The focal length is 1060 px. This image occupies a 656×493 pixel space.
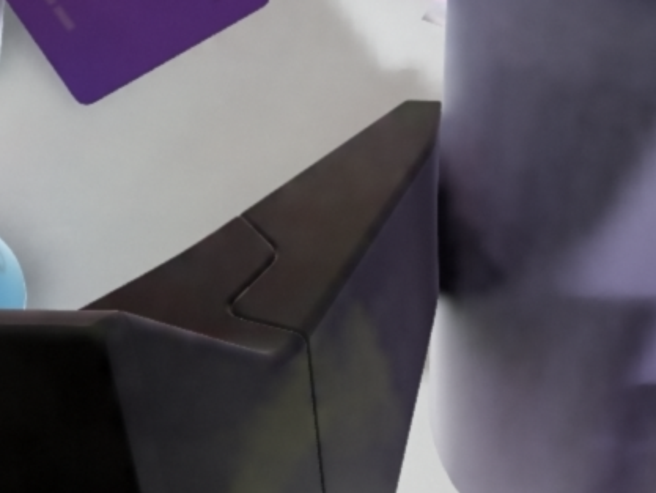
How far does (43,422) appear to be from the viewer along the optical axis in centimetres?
4.2

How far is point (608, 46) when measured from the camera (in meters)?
0.062

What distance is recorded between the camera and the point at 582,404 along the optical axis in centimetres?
9.2

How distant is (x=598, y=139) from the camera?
6.6 cm

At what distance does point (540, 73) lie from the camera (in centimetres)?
6.6

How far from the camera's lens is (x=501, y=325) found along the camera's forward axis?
0.091 m

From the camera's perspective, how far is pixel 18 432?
0.138 ft

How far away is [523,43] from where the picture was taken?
6.6 cm

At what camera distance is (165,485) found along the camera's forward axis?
45 millimetres

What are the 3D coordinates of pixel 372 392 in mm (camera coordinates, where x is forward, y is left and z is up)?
(80, -4, -11)
